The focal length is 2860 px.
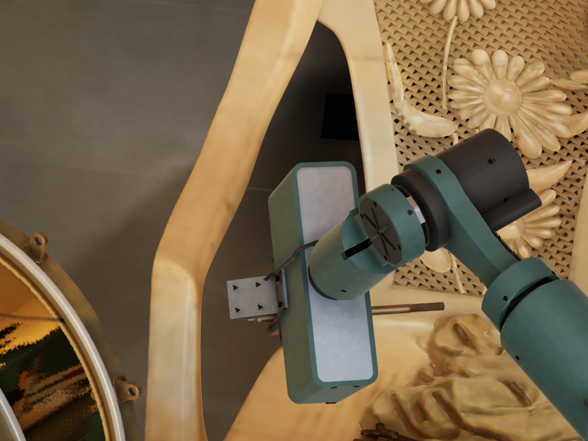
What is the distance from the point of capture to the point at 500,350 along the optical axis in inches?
107.33

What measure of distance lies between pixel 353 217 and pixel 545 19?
914 millimetres

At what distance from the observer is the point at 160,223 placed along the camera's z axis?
3.780 m

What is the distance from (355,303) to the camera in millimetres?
1924

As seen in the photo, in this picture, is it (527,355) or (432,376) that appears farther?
(432,376)

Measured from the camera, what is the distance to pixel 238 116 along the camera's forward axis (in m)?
2.681

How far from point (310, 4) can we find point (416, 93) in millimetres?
133

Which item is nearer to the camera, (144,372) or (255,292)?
(255,292)

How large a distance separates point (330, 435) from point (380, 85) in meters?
0.351

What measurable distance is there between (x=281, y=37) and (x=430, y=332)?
0.325 meters

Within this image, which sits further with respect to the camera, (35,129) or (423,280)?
(35,129)

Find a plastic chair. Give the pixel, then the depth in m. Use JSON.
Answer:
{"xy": [190, 234], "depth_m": 2.508}

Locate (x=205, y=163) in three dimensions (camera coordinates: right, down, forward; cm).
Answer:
(-8.1, -5.2, 262.3)

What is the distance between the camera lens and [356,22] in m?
2.724

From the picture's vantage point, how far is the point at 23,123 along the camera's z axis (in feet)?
13.194

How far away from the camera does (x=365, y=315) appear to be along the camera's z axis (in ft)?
6.311

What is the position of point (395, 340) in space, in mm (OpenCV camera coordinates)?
(98, 117, 2769)

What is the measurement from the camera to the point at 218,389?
134.70 inches
